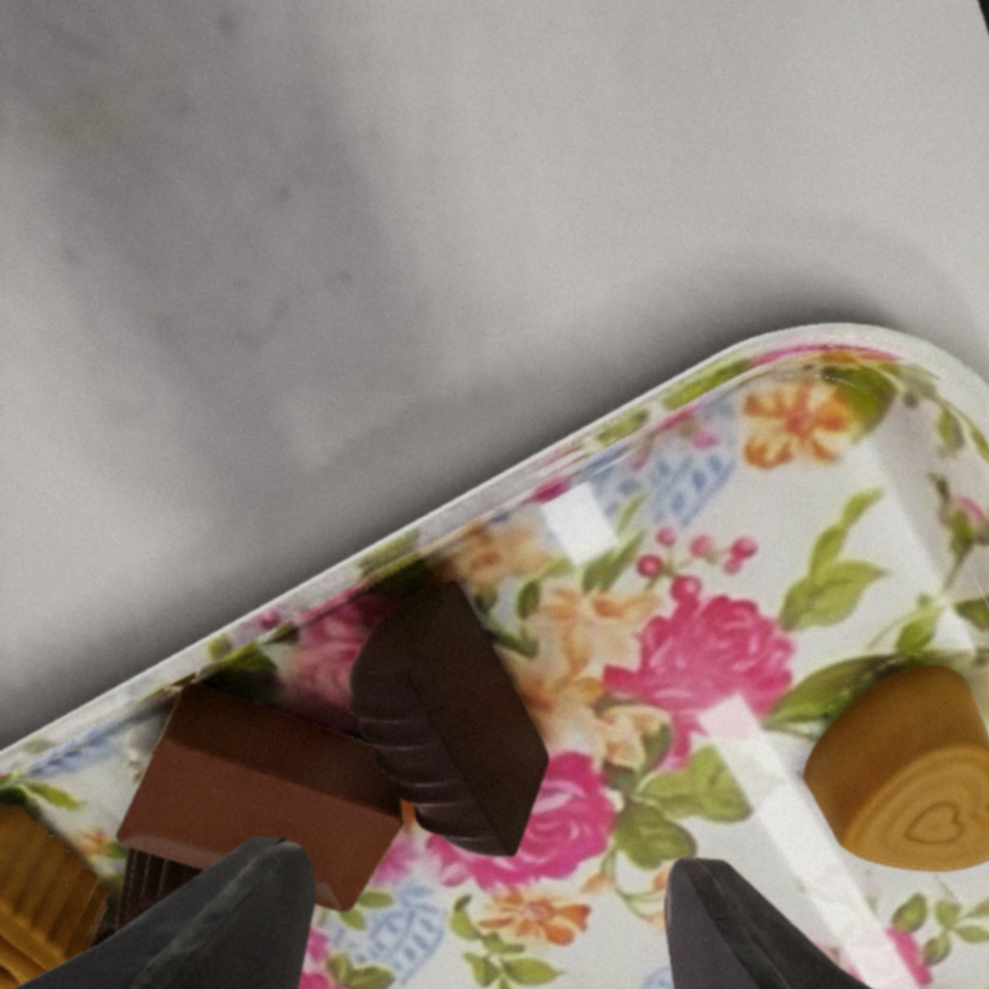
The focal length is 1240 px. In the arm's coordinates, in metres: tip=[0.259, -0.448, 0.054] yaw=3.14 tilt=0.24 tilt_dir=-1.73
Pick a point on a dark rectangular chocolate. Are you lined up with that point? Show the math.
Dark rectangular chocolate: pixel (449, 675)
Going straight down, the gripper lands at: (488, 621)
Gap right in the image ~ -0.005 m
Gap up in the image ~ 0.001 m
Image right, in the arm's axes = (cos(yaw), sin(yaw)) = (cos(3.14), sin(3.14)) = (-1.000, 0.002)
Image up, in the arm's axes = (-sin(yaw), cos(yaw)) = (-0.002, -1.000)
Move = gap right * image right + gap up * image up = -0.005 * (-1.000, 0.002) + 0.001 * (-0.002, -1.000) = (0.005, -0.001) m
New position = tip + move = (0.259, -0.448) + (0.005, -0.001) = (0.264, -0.449) m
Length of the move = sqrt(0.005**2 + (-0.001)**2) = 0.005 m
Lined up (within 0.02 m)? 0.005 < 0.02, so yes
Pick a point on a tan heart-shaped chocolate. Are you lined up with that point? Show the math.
Tan heart-shaped chocolate: pixel (917, 761)
Going straight down, the gripper lands at: (488, 621)
Gap right in the image ~ 0.060 m
Gap up in the image ~ -0.013 m
Image right, in the arm's axes = (cos(yaw), sin(yaw)) = (cos(3.14), sin(3.14)) = (-1.000, 0.002)
Image up, in the arm's axes = (-sin(yaw), cos(yaw)) = (-0.002, -1.000)
Move = gap right * image right + gap up * image up = 0.060 * (-1.000, 0.002) + (-0.013) * (-0.002, -1.000) = (-0.060, 0.013) m
New position = tip + move = (0.259, -0.448) + (-0.060, 0.013) = (0.199, -0.435) m
Length of the move = sqrt((-0.060)**2 + 0.013**2) = 0.061 m
Lined up (within 0.02 m)? 0.061 >= 0.02, so no
